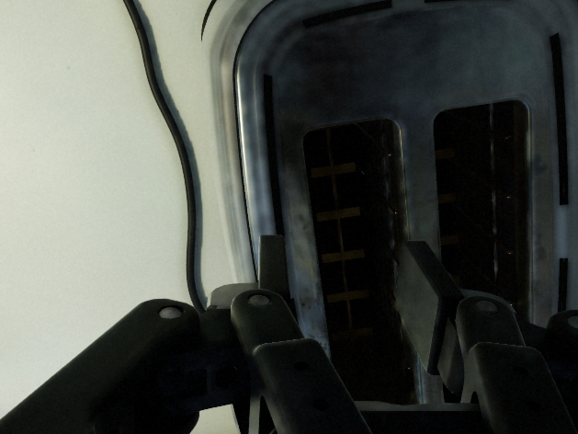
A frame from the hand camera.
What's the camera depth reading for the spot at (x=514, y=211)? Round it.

25 cm

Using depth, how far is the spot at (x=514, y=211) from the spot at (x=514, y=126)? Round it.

4 cm

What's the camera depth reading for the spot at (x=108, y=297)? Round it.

42 cm

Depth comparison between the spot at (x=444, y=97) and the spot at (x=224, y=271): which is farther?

the spot at (x=224, y=271)

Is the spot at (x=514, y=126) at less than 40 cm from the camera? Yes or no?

yes

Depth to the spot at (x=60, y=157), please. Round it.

39 cm

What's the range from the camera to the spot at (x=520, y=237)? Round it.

24 cm

